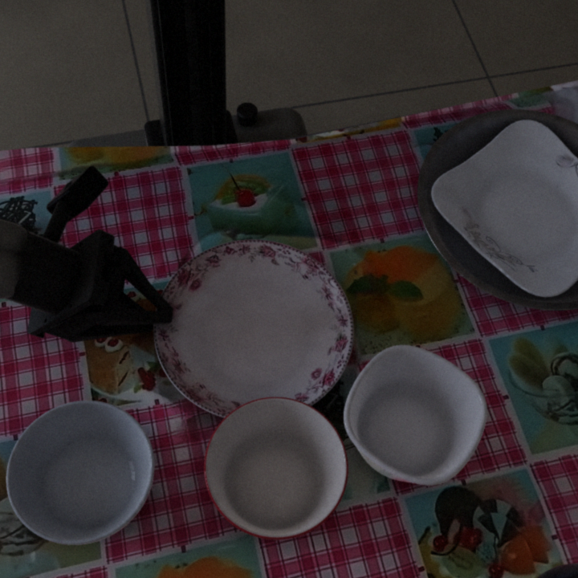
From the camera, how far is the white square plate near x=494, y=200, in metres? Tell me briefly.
Roughly 0.836 meters.

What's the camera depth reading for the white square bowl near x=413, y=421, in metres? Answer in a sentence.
It's about 0.720 meters away.

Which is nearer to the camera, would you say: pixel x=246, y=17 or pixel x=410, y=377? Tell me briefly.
Pixel x=410, y=377, I think.

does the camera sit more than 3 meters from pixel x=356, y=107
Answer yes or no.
No.

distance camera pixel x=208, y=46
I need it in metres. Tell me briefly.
1.174 meters.

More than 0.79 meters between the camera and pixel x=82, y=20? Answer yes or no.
Yes.

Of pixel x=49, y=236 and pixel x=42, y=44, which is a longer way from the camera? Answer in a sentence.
Pixel x=42, y=44 is further away.

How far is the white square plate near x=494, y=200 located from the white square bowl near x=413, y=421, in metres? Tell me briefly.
~0.261 meters

